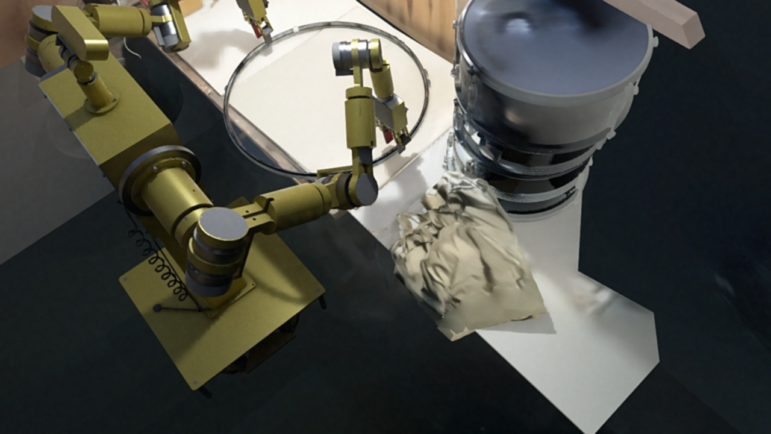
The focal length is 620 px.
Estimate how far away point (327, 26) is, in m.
1.961
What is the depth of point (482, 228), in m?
1.438
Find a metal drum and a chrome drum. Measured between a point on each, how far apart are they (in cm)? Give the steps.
Metal drum: at (511, 97), depth ≈ 117.9 cm
Chrome drum: at (524, 199), depth ≈ 147.6 cm
Difference across the image ≈ 20.7 cm
Depth difference = 147.6 - 117.9 = 29.7 cm
Straight-line distance = sqrt(difference across the image^2 + depth difference^2) = sqrt(20.7^2 + 29.7^2) = 36.2 cm
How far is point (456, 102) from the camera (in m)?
1.396
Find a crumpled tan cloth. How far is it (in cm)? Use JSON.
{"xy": [486, 287], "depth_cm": 141.6}
